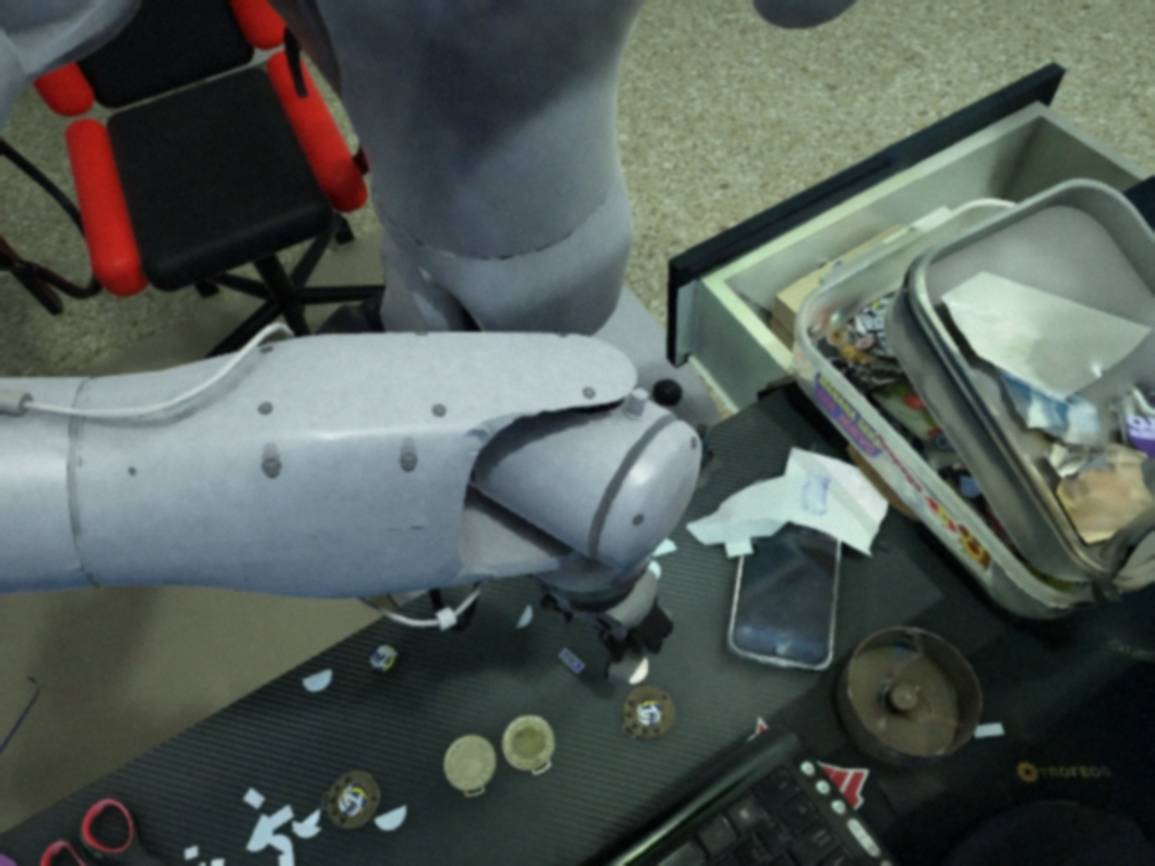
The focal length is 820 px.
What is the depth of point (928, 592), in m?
0.621
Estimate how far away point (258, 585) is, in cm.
32.8
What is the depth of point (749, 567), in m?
0.633
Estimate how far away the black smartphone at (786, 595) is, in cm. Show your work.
Real size ≈ 7.4 cm
Edge pixels: (734, 588), (835, 602)
Apparent size = √((835 − 734)² + (602 − 588)²) = 102 px
Distance = focal length × real size / apparent size = 820 × 7.4 / 102 = 59.5 cm
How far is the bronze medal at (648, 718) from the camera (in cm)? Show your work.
Real size ≈ 3.7 cm
Edge pixels: (648, 685), (648, 739)
Apparent size = 739 − 685 = 54 px
Distance = focal length × real size / apparent size = 820 × 3.7 / 54 = 56.2 cm
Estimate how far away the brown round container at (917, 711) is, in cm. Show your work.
Real size ≈ 9.2 cm
Edge pixels: (880, 759), (940, 638)
Apparent size = √((940 − 880)² + (759 − 638)²) = 135 px
Distance = focal length × real size / apparent size = 820 × 9.2 / 135 = 55.9 cm
